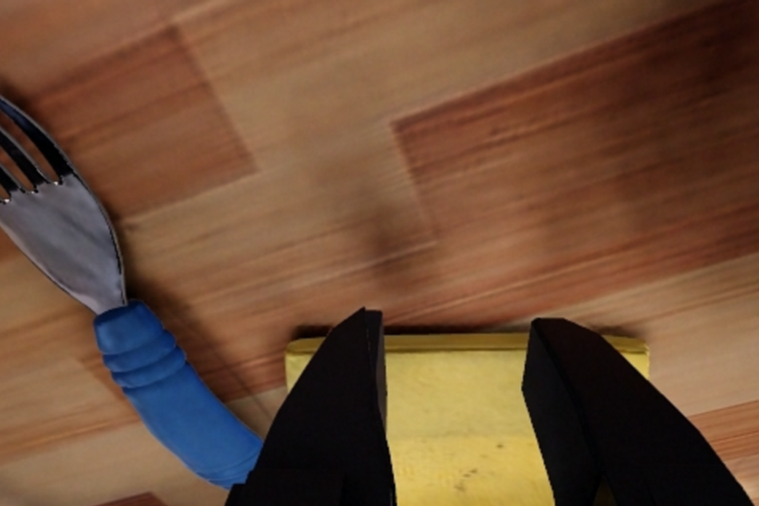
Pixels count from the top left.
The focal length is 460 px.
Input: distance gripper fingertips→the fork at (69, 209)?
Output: 9.2 cm from the fingertips.
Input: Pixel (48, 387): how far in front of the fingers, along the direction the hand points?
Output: 2.2 cm in the pointing direction.
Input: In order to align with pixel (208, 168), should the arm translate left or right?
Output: Pixel (208, 168)? left.
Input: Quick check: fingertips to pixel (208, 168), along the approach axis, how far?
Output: Estimated 2.2 cm.
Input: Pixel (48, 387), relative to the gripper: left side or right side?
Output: Left, that's it.
